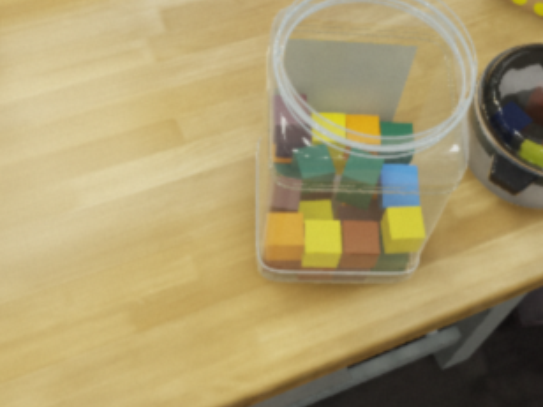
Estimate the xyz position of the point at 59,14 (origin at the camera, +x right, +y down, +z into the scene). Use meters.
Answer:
(-0.173, -0.154, 0.713)

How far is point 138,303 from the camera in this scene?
23.60 inches

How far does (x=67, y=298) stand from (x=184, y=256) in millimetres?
85

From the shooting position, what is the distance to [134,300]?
1.971 feet

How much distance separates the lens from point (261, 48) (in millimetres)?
712

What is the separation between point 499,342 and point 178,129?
35.48 inches

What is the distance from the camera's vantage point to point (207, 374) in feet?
1.897

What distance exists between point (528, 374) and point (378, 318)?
85.9 centimetres

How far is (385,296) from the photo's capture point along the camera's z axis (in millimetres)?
613

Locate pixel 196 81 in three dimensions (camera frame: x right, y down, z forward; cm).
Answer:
(-6.0, -9.9, 69.2)

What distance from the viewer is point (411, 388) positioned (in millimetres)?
1338

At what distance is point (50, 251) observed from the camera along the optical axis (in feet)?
2.016

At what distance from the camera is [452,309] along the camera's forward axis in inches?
24.09
